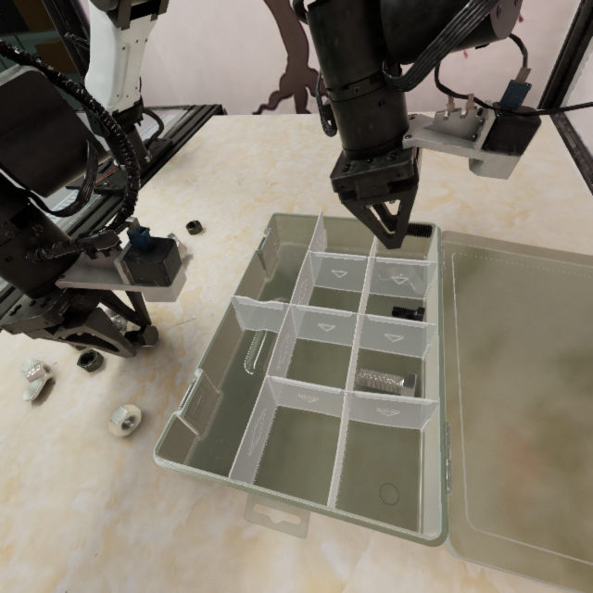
For the black nut at (95, 365) versus the silver screw at (397, 384), the deeper object is the black nut.
Measured in 3D, the distance from the black nut at (95, 365) to the silver nut at (133, 412) is 4 inches.
The z-distance from the camera to the silver nut at (133, 412) is 11 inches.
Of the surface at (37, 216) and the surface at (239, 258), the one sitting further away is the surface at (239, 258).
The depth offset of the surface at (78, 370) relative to the surface at (60, 238) is 3 inches.
